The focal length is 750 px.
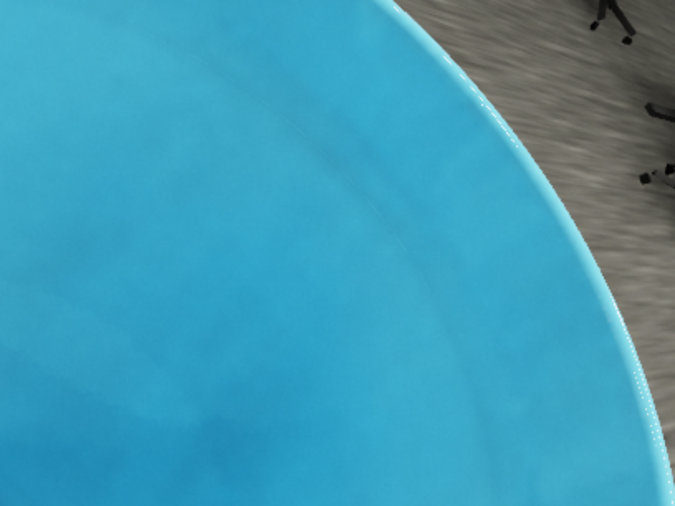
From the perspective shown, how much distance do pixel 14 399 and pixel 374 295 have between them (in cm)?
6.7

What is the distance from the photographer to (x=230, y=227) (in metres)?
0.085

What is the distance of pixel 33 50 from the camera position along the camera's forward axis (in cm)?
6.8

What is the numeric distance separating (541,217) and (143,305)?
0.052 metres

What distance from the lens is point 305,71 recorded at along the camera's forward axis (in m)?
0.073

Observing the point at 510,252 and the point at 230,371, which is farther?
the point at 230,371

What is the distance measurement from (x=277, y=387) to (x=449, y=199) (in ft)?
0.106

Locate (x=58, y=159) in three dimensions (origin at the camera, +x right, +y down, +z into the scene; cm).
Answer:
(-3.0, -1.0, 8.0)

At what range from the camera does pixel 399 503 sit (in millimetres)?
73

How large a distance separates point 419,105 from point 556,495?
0.118ft

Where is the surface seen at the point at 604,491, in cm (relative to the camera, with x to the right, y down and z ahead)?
(2.0, 1.8, 5.7)

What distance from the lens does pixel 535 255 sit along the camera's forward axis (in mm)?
67

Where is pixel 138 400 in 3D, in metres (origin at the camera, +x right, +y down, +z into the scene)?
(-0.028, 0.021, 0.105)

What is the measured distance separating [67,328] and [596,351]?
7.0cm

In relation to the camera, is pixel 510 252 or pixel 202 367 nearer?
pixel 510 252

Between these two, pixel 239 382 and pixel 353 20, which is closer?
pixel 353 20

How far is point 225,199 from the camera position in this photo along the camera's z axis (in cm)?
8.3

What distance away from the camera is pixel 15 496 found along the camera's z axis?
128 millimetres

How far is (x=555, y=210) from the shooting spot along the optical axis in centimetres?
6.6

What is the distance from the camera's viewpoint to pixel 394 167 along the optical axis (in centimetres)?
7.5
